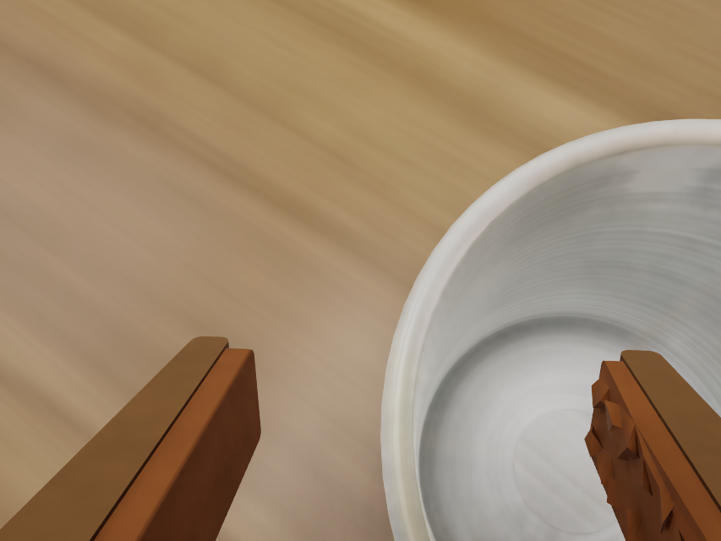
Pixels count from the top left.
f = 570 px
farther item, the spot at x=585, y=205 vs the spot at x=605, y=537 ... the spot at x=605, y=537
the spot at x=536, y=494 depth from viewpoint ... 14.4 centimetres
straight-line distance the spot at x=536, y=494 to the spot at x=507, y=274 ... 6.7 centimetres
